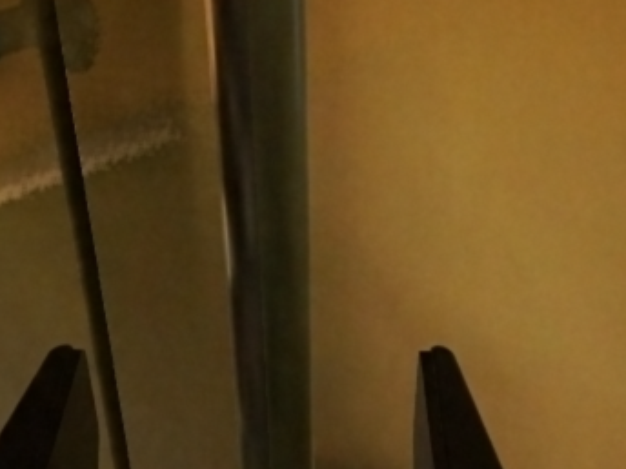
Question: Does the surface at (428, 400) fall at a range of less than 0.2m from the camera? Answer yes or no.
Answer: yes

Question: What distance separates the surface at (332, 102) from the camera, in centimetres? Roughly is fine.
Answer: The range from the camera to the surface at (332, 102) is 16cm.

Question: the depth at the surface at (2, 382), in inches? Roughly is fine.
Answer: In this image, the depth of the surface at (2, 382) is roughly 15in.

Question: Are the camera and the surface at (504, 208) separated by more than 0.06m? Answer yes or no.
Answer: yes

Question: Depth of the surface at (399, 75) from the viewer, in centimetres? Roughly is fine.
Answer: The surface at (399, 75) sits 15cm from the camera.

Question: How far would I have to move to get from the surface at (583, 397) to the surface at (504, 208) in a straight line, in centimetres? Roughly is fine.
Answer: The actual distance between the surface at (583, 397) and the surface at (504, 208) is close to 3cm.

